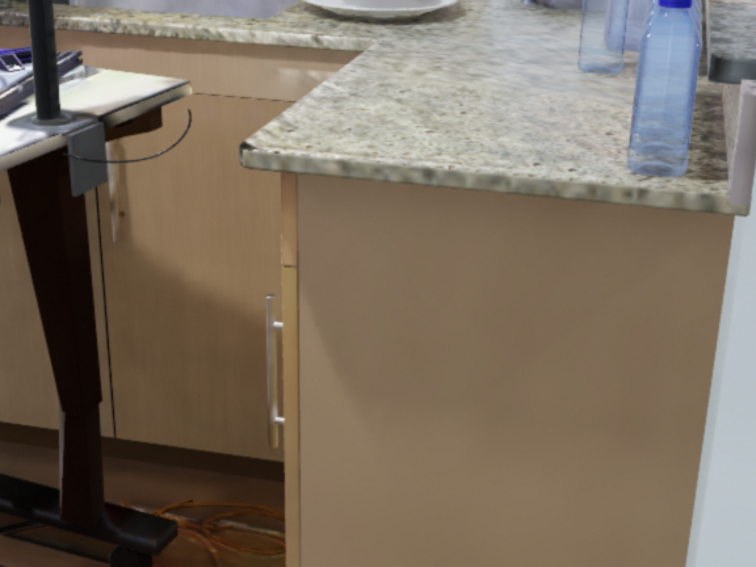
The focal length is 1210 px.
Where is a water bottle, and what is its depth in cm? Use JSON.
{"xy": [608, 50], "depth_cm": 158.0}
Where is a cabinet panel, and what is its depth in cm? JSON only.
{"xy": [286, 210], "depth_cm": 131.7}
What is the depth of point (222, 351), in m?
2.043
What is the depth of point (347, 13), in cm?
191.0
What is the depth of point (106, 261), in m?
2.026
